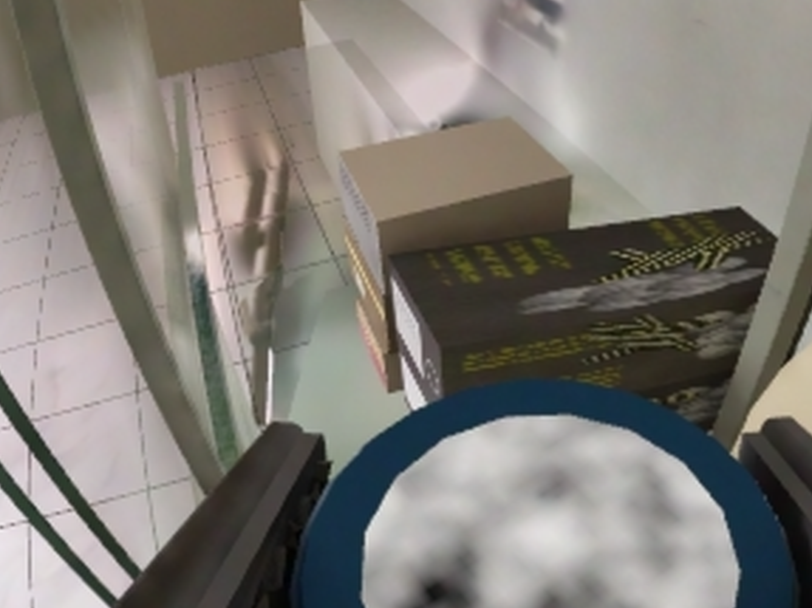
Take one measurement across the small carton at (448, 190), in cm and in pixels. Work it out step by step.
True span ≈ 12.0 cm
Edge pixels: (351, 227), (551, 152)
Apparent span = sqrt((551 - 351)^2 + (227 - 152)^2) = 214 px
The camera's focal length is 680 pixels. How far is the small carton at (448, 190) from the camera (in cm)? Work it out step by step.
Depth = focal length * true span / apparent span = 680 * 12.0 / 214 = 38.1 cm
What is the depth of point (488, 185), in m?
0.356
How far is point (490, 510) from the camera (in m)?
0.049
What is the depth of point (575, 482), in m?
0.051
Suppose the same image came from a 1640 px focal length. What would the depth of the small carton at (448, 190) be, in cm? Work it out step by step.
Depth = focal length * true span / apparent span = 1640 * 12.0 / 214 = 92.0 cm
